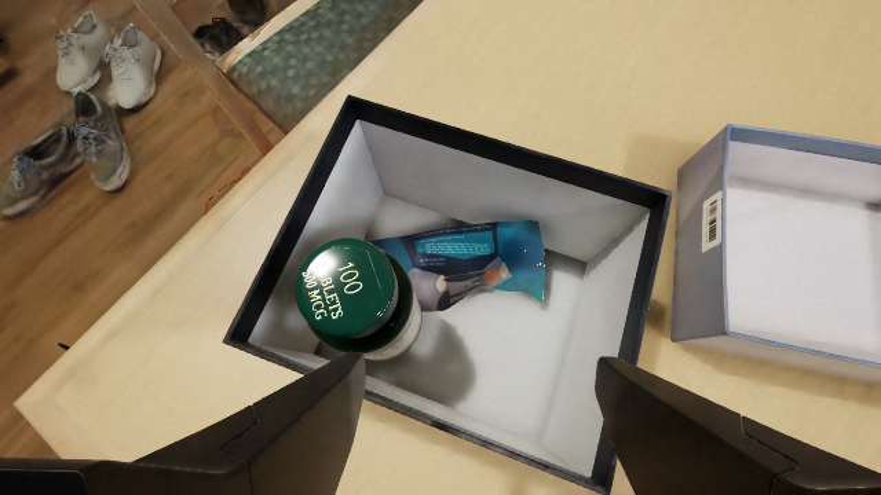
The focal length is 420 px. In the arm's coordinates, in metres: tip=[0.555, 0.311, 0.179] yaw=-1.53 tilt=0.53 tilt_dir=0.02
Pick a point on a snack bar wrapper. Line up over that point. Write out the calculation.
Snack bar wrapper: pixel (505, 264)
Spot straight below the gripper: (459, 375)
Error right in the picture ≈ 0.027 m
Error up in the picture ≈ 0.064 m
Picture right, in the arm's axes = (cos(yaw), sin(yaw)) = (cos(-1.53), sin(-1.53)) = (0.041, -0.999)
Picture up, in the arm's axes = (-sin(yaw), cos(yaw)) = (0.999, 0.041)
Move = error right × picture right + error up × picture up = 0.027 × (0.041, -0.999) + 0.064 × (0.999, 0.041) = (0.065, -0.024) m
Goal = tip + move = (0.555, 0.311) + (0.065, -0.024) = (0.620, 0.287) m
Length of the move = √(0.065² + (-0.024)²) = 0.069 m
Lined up to begin with (within 0.02 m)? 0.069 ≥ 0.02, so no
